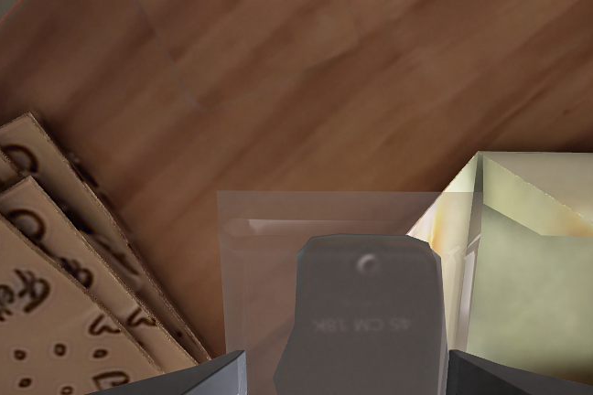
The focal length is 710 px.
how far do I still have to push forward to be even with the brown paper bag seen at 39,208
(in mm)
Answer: Approx. 99 mm.
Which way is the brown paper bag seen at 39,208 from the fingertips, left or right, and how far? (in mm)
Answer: 121 mm left.
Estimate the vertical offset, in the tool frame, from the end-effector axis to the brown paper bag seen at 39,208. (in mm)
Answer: 17 mm up.
